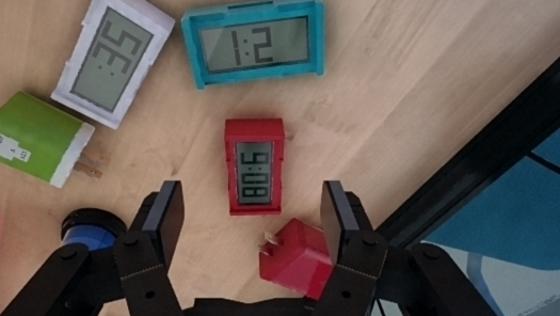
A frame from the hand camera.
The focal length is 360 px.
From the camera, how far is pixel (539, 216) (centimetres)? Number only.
65.4
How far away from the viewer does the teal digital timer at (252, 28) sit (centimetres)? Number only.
16.3
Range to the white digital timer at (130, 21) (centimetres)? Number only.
15.6
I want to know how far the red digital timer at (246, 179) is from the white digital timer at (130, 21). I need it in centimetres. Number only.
10.6
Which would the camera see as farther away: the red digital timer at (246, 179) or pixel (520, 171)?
pixel (520, 171)
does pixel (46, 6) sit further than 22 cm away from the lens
No
